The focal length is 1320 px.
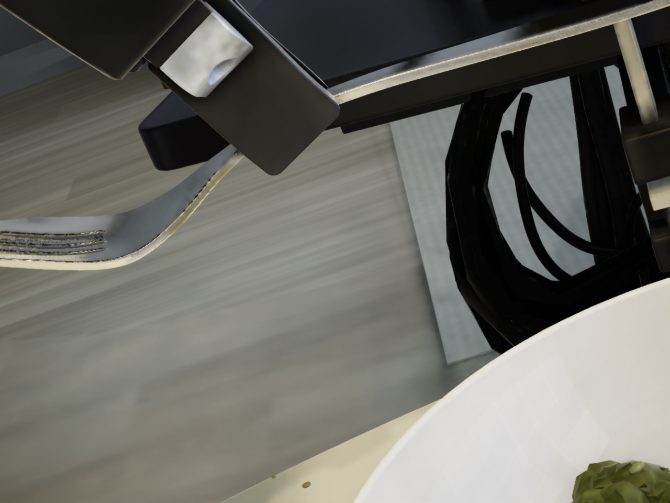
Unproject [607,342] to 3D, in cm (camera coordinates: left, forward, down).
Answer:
(-6.6, 32.1, 2.2)

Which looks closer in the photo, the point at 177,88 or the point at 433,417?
the point at 177,88

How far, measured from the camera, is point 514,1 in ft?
1.598

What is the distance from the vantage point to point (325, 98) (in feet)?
0.924

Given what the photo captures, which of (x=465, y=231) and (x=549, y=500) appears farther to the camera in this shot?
(x=465, y=231)

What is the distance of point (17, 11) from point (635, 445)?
0.180 meters

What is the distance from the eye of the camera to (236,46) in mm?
264

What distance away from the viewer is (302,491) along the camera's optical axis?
1.322ft

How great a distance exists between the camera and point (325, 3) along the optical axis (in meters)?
0.600

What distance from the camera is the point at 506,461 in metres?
0.312

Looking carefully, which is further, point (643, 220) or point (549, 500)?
point (643, 220)

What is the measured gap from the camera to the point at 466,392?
310 millimetres

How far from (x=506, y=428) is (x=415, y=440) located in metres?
0.026

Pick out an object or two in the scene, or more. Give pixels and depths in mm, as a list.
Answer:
- silver fork [80,234]: 301 mm

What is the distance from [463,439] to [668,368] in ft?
0.180

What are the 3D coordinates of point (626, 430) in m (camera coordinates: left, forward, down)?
(-0.071, 0.320, 0.043)

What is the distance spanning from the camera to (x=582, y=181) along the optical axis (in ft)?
2.020

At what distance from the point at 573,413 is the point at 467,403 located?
0.028 meters
